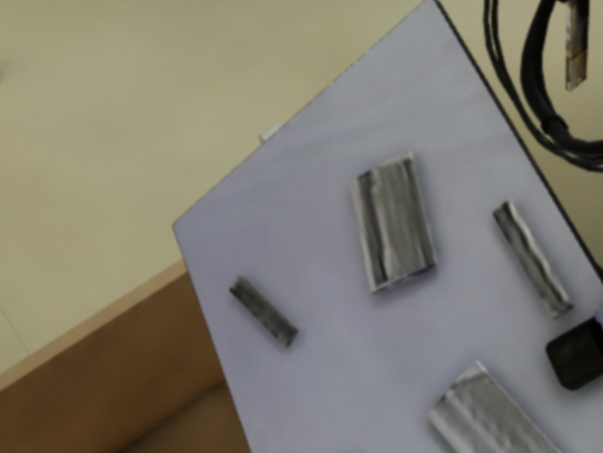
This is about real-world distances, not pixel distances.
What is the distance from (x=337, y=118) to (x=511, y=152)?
0.109 meters

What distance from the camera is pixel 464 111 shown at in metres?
0.571

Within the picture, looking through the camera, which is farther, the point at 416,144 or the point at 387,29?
the point at 387,29

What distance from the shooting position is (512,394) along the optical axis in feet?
1.686

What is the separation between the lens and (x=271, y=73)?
1728mm

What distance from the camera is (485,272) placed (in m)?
0.539

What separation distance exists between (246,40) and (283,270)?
47.15 inches

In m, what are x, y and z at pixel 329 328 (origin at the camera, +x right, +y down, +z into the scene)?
(0.013, 0.050, 0.587)

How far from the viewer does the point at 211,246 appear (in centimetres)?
65.5

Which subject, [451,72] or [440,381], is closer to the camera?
[440,381]

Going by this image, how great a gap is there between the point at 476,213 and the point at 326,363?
104 mm

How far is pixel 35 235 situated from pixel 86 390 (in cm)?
83.2

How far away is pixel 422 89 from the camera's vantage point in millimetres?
591

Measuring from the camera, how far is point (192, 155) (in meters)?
1.660

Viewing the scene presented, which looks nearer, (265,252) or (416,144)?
(416,144)

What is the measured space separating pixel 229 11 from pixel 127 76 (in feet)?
0.615

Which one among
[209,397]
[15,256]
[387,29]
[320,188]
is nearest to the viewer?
[320,188]

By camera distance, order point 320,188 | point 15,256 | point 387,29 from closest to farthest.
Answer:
point 320,188
point 15,256
point 387,29

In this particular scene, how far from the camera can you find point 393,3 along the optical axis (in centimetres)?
177.5

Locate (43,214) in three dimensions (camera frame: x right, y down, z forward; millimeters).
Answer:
(-354, -16, 1636)

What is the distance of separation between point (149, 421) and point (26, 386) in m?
0.139

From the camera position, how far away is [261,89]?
171.3 cm

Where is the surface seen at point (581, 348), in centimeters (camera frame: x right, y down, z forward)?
(11.4, 5.0, 49.4)
